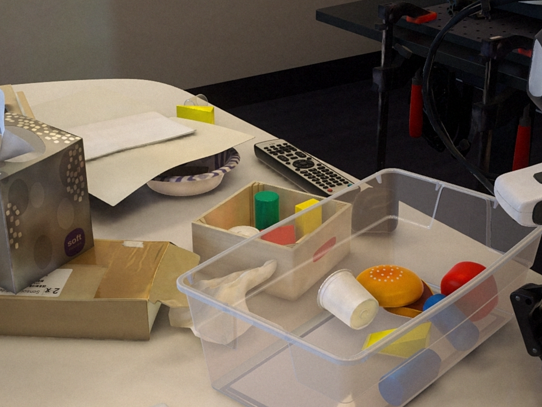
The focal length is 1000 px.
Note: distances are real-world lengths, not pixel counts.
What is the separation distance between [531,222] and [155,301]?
14.97 inches

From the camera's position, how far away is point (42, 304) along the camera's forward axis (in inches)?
38.68

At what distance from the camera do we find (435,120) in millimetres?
957

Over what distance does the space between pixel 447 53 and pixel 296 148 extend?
0.793 feet

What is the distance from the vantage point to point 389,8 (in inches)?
55.46

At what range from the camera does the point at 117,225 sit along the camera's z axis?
4.035ft

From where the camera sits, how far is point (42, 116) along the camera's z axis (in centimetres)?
145.8

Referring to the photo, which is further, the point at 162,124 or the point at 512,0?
the point at 162,124

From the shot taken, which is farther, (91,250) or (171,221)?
(171,221)

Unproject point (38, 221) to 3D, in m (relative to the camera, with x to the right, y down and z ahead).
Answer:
(-0.228, 0.018, 0.983)

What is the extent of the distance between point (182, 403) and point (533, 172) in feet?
1.203

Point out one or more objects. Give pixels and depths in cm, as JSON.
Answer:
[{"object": "remote control", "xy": [333, 183], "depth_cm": 128.5}, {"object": "white folded paper", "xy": [133, 129], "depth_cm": 139.4}, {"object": "white cup", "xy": [346, 287], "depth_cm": 99.7}]

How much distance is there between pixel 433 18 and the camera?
1.463 meters

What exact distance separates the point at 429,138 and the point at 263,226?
1.943ft

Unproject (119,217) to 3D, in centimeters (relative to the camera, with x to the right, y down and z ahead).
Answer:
(-18.9, 1.8, 124.9)

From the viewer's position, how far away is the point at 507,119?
1.316 meters

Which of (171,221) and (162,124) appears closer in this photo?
(171,221)

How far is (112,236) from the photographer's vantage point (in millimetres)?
1201
